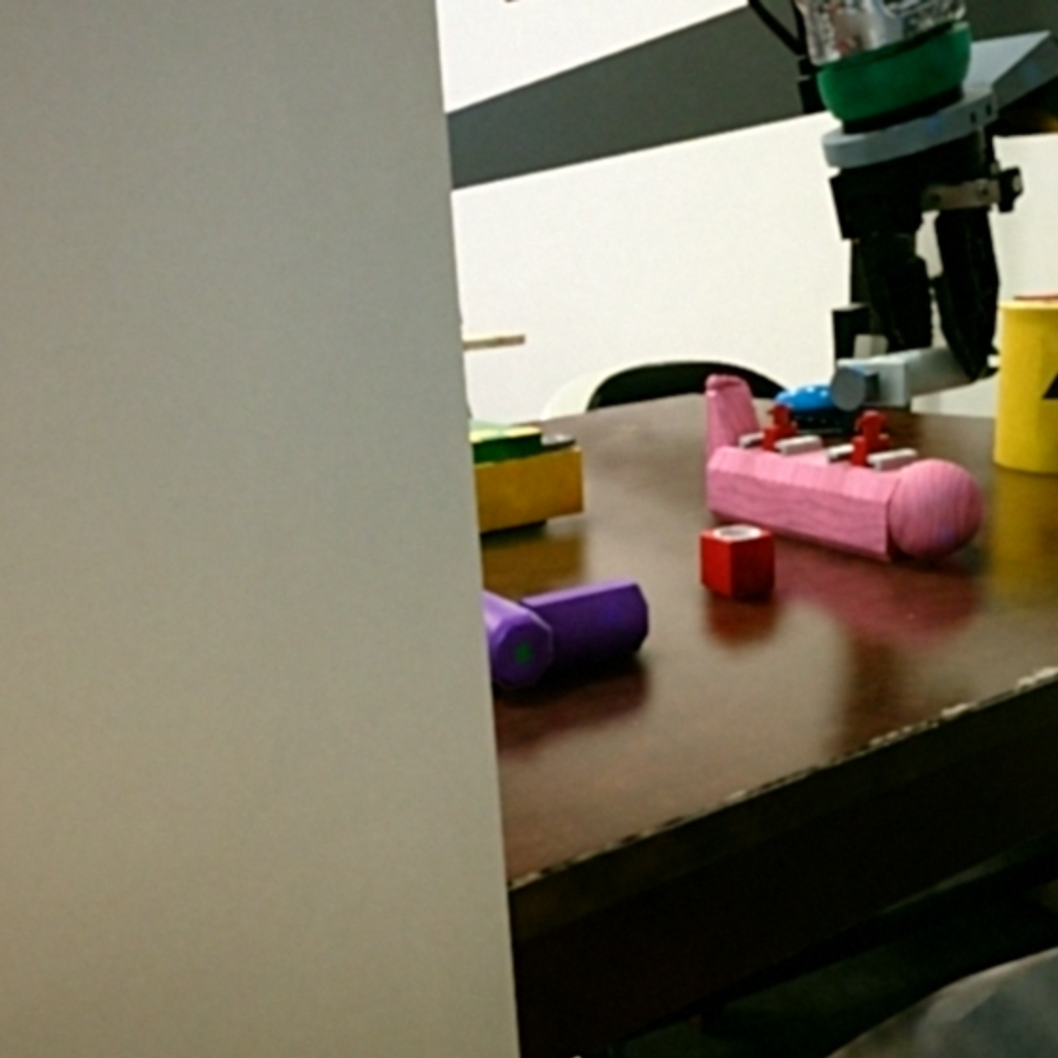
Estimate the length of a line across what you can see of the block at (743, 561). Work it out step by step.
True size ≈ 3.3 cm
Edges: (699, 561), (774, 561)
Size in the image = 774 − 699 = 75 px
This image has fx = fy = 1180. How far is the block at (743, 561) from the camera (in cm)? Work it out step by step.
Distance from the camera = focal length × true size / size in the image = 1180 × 3.3 / 75 = 51.9 cm
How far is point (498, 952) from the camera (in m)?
0.253
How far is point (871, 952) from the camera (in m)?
1.505
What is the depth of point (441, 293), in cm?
21.6
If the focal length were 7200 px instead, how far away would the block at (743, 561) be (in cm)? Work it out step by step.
Distance from the camera = focal length × true size / size in the image = 7200 × 3.3 / 75 = 316.8 cm
